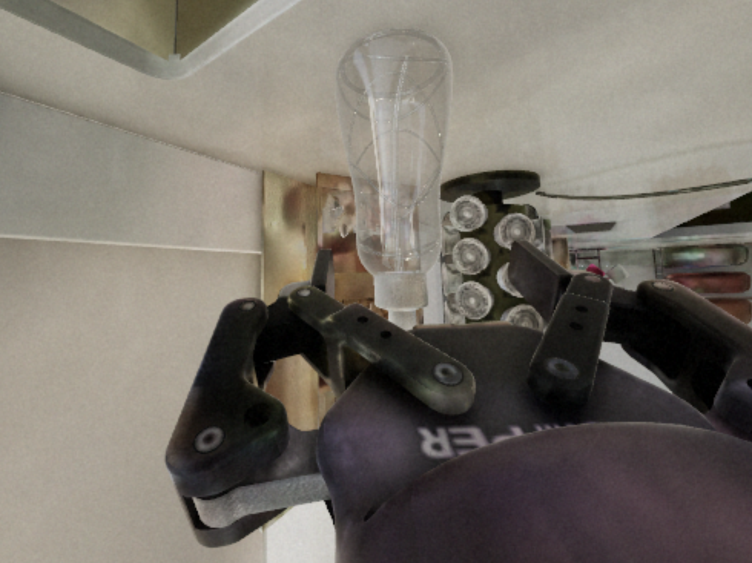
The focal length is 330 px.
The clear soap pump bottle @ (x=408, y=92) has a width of 6 cm.
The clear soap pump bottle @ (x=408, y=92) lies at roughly 17 cm from the camera.
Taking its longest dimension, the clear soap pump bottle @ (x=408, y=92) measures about 13 cm.
